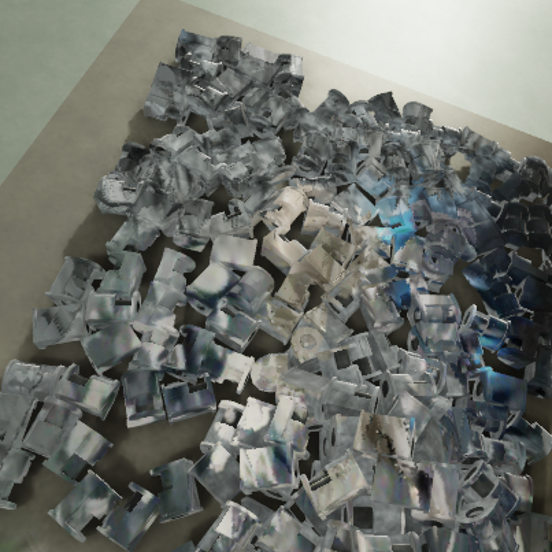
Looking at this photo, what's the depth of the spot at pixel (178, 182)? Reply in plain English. 587mm.
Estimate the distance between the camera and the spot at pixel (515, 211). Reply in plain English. Depth: 626mm.
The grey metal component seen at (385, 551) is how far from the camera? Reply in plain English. I'd say 376mm.
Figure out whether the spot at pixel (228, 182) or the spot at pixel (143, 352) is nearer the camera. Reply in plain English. The spot at pixel (143, 352) is in front.
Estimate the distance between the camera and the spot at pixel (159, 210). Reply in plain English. It's roughly 566mm from the lens.
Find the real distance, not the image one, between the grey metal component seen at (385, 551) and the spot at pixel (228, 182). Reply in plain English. 355mm
